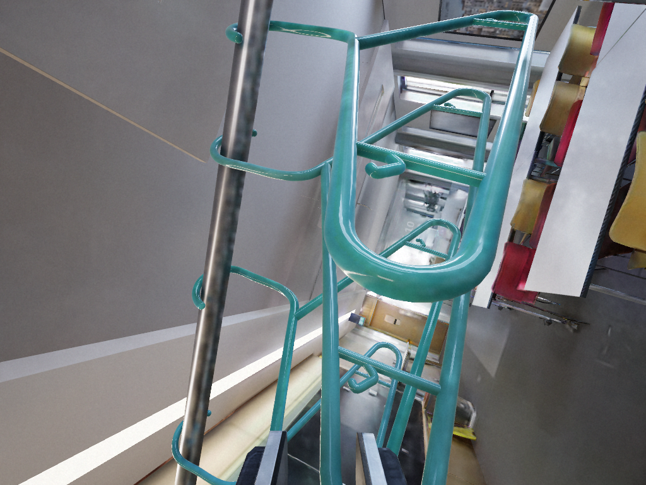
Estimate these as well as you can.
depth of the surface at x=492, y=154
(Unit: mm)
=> Maybe 122 millimetres.
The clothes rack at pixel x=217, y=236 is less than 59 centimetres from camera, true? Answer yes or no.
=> yes
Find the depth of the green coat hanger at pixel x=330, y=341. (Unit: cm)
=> About 15.6 centimetres from the camera.
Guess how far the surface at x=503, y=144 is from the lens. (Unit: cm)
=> I'd estimate 12.5 centimetres.
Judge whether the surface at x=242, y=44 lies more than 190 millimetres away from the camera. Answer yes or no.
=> yes
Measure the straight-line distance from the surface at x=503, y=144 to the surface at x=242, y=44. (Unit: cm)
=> They're about 23.0 centimetres apart.
